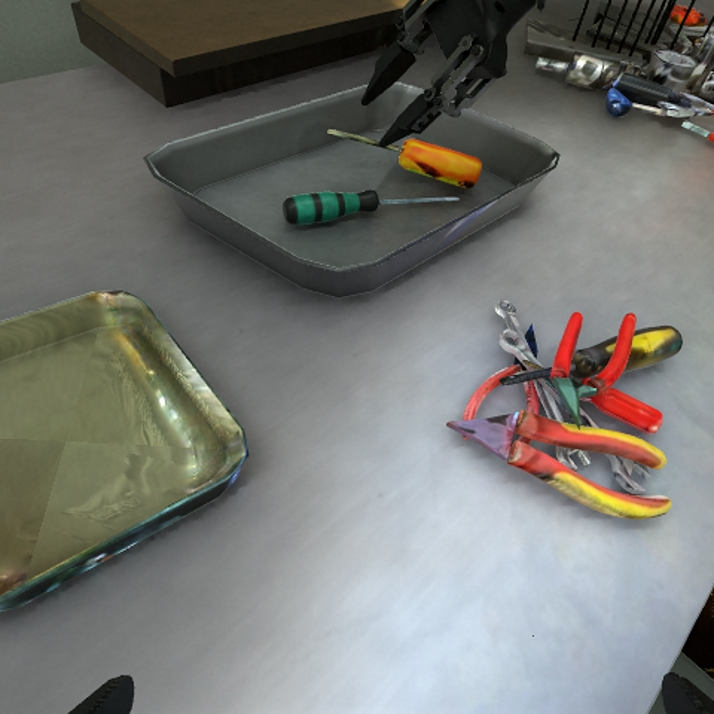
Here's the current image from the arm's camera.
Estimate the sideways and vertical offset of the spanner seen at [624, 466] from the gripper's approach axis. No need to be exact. right by 16 cm / down by 9 cm
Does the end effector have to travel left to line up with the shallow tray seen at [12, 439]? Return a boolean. true
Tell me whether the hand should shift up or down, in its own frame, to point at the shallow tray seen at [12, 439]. down
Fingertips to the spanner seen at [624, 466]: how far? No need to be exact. 35 cm
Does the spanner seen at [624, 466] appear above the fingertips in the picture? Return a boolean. true
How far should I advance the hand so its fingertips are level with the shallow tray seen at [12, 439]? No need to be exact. 25 cm
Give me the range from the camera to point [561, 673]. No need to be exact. 32 cm
